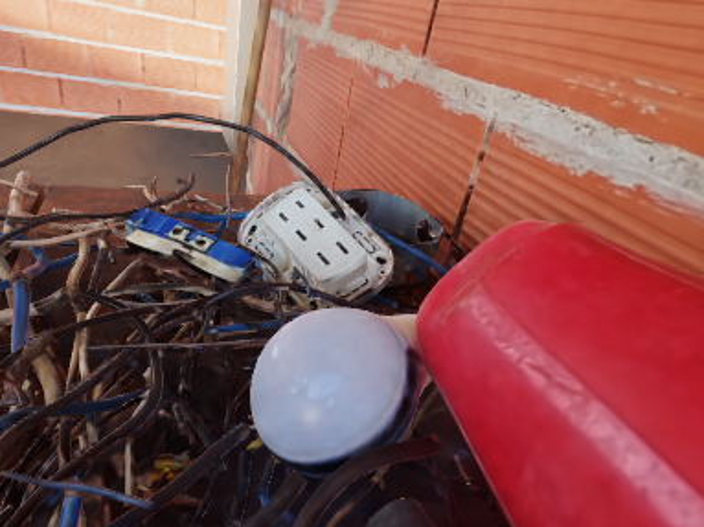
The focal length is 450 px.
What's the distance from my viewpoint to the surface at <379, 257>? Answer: Roughly 0.283 m from the viewpoint.
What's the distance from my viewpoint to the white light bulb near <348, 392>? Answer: Roughly 0.150 m from the viewpoint.
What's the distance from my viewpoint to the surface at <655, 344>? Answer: Roughly 0.099 m from the viewpoint.
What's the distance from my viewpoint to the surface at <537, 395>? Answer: Roughly 0.108 m from the viewpoint.
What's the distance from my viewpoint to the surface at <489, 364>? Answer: Roughly 0.128 m from the viewpoint.
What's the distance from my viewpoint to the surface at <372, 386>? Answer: Roughly 0.152 m from the viewpoint.
